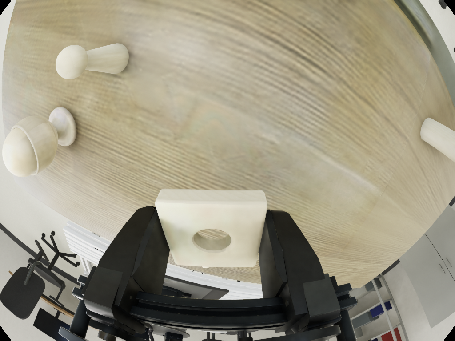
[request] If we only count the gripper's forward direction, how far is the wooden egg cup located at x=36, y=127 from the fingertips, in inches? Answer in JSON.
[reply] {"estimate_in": 1.3}
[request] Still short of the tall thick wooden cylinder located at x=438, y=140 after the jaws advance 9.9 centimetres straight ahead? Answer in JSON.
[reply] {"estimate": false}
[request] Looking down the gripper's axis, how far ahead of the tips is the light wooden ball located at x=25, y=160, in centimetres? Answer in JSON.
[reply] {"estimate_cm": 1.3}
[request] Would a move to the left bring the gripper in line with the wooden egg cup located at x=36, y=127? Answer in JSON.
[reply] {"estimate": true}
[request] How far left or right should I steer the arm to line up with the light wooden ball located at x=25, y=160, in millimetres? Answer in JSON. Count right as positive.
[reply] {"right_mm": -140}
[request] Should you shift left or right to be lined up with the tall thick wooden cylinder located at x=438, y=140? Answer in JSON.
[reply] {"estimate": "right"}
